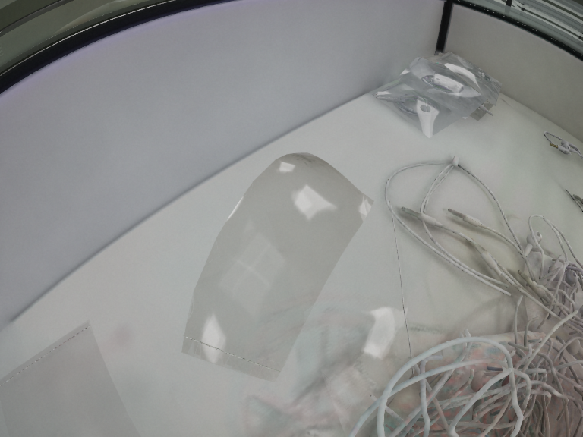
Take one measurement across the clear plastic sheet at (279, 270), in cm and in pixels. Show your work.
Physical size ≈ 6.3 cm
Endpoints: (217, 236), (320, 293)
Size in the image = √((320 - 217)² + (293 - 236)²) = 118 px
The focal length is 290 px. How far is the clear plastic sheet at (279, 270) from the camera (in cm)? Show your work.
Depth = focal length × physical size / size in the image = 290 × 6.3 / 118 = 15.5 cm
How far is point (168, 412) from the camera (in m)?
0.112
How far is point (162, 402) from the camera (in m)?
0.115
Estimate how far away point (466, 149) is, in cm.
25.5
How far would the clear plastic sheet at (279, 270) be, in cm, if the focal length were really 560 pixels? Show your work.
Depth = focal length × physical size / size in the image = 560 × 6.3 / 118 = 29.9 cm
